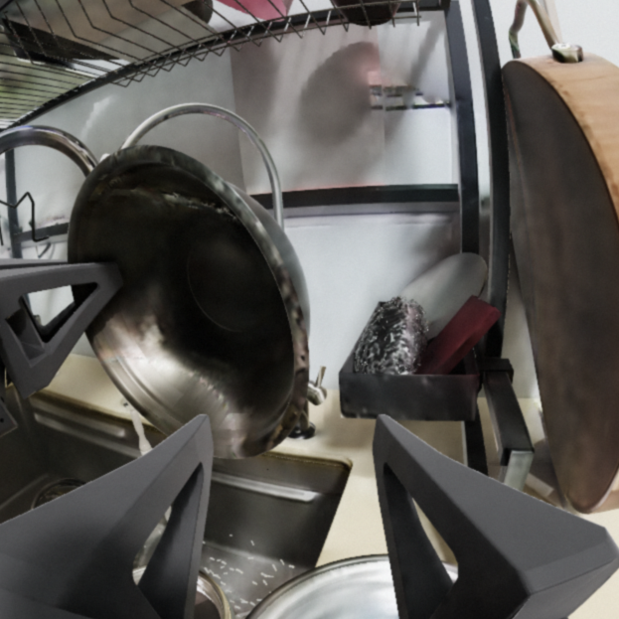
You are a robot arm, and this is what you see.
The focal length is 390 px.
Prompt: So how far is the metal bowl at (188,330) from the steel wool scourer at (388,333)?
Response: 0.141 m

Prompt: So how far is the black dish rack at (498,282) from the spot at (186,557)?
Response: 0.248 m

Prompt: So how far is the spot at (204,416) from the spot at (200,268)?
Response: 0.123 m

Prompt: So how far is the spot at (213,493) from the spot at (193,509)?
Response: 0.408 m

